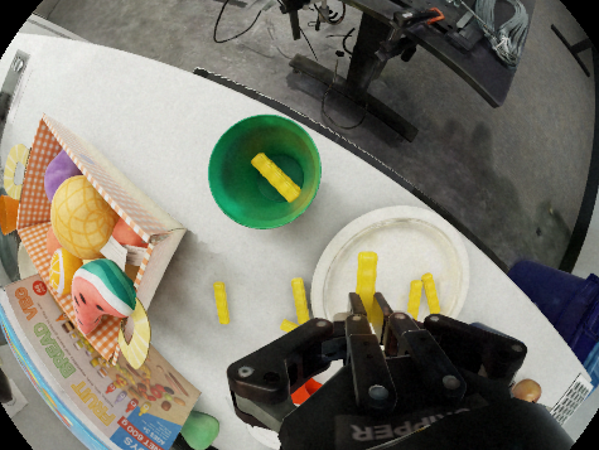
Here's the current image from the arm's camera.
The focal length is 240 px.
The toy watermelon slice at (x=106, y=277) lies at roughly 14 centimetres from the camera.
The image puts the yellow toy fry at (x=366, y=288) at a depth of 15 centimetres.
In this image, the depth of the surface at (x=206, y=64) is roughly 105 centimetres.
